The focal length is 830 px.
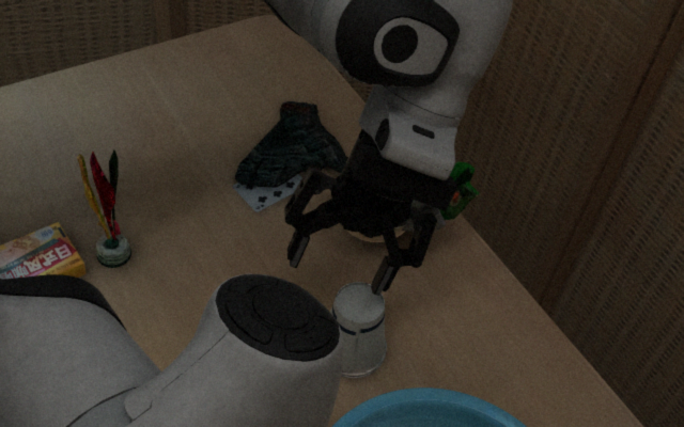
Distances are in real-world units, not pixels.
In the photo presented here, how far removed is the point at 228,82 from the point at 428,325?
1.624ft

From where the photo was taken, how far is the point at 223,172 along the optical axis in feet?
3.664

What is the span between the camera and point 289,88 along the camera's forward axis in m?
1.240

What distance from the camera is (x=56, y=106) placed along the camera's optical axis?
3.840 ft

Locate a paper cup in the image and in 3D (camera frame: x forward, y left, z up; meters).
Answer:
(355, 296), at (0.894, -0.014, -0.090)

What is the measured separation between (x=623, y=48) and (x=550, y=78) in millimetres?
174

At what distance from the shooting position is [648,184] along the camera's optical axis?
124.3cm

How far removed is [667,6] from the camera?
43.30 inches

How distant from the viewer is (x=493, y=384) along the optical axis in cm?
94.1

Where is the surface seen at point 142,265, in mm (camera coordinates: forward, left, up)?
(1006, 243, -63)

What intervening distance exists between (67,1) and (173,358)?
885mm

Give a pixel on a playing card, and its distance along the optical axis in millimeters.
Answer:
(258, 202), 1084 millimeters

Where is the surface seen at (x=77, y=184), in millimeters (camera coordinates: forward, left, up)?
(1080, 346, 38)

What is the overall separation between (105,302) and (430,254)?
2.083 ft

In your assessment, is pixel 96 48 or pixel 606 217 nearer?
pixel 606 217

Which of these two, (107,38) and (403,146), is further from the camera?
(107,38)

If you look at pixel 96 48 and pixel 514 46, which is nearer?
pixel 514 46

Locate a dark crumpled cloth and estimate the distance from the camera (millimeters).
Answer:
(305,127), 1162 millimeters

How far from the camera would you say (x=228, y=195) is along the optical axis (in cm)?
109.0

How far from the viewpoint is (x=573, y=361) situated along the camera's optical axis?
971 millimetres
